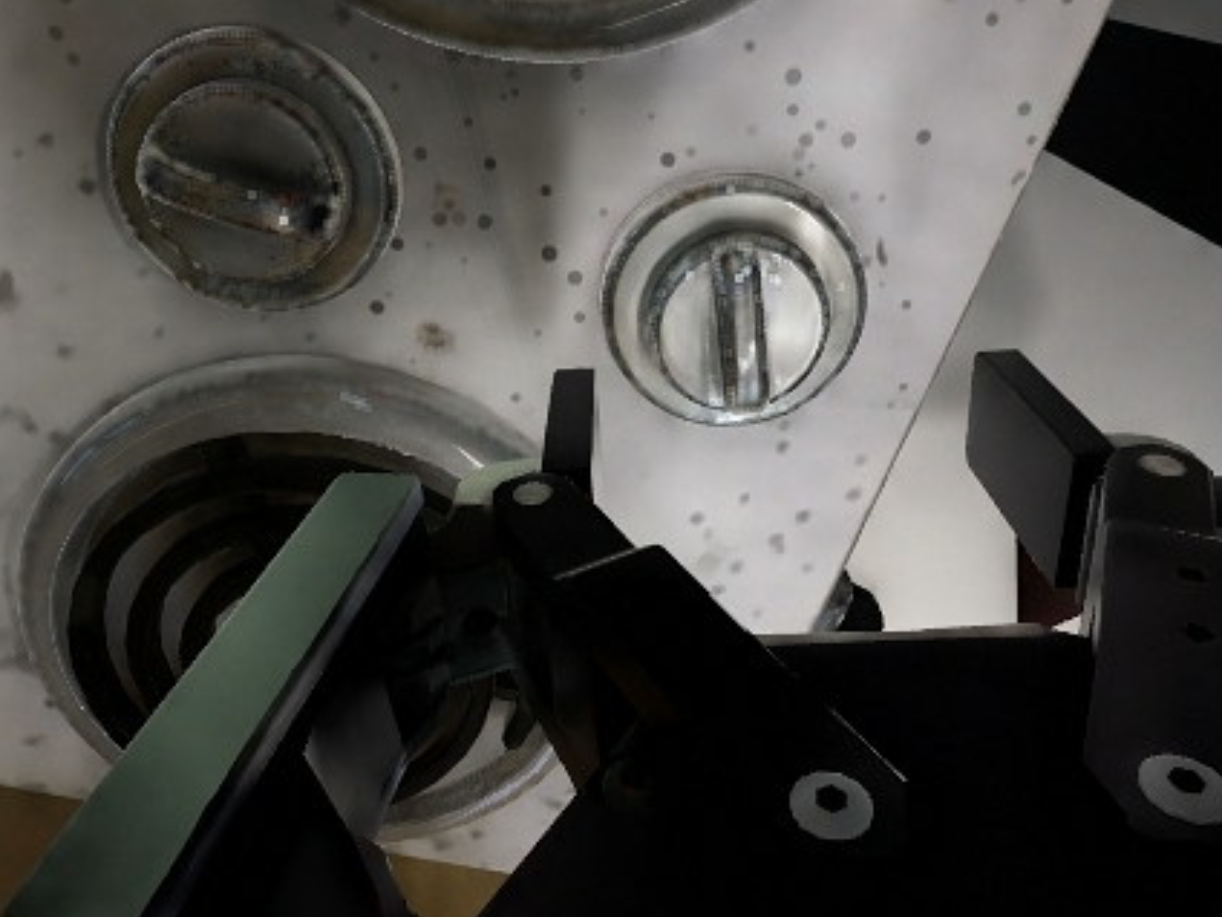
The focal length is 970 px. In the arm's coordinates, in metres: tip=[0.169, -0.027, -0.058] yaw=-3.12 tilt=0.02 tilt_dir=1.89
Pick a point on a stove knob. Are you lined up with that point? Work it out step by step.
Stove knob: pixel (742, 338)
Going straight down, the gripper lands at: (765, 349)
Gap right in the picture ≈ -0.005 m
Gap up in the picture ≈ 0.004 m
Picture right, in the arm's axes = (cos(yaw), sin(yaw)) = (cos(-3.12), sin(-3.12)) = (-1.000, -0.022)
Picture up, in the arm's axes = (-sin(yaw), cos(yaw)) = (0.022, -1.000)
Move = gap right * picture right + gap up * picture up = -0.005 * (-1.000, -0.022) + 0.004 * (0.022, -1.000) = (0.005, -0.004) m
Target = tip + move = (0.169, -0.027) + (0.005, -0.004) = (0.174, -0.031) m
Length of the move = sqrt(0.005^2 + (-0.004)^2) = 0.006 m
Lined up (within 0.02 m)? 0.006 < 0.02, so yes
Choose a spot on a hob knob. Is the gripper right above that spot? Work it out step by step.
Hob knob: pixel (226, 206)
Going straight down, the gripper lands at: (765, 349)
Gap right in the picture ≈ -0.093 m
Gap up in the picture ≈ 0.034 m
Picture right, in the arm's axes = (cos(yaw), sin(yaw)) = (cos(-3.12), sin(-3.12)) = (-1.000, -0.022)
Picture up, in the arm's axes = (-sin(yaw), cos(yaw)) = (0.022, -1.000)
Move = gap right * picture right + gap up * picture up = -0.093 * (-1.000, -0.022) + 0.034 * (0.022, -1.000) = (0.094, -0.032) m
Target = tip + move = (0.169, -0.027) + (0.094, -0.032) = (0.263, -0.059) m
Length of the move = sqrt(0.094^2 + (-0.032)^2) = 0.099 m
Lined up (within 0.02 m)? 0.099 >= 0.02, so no
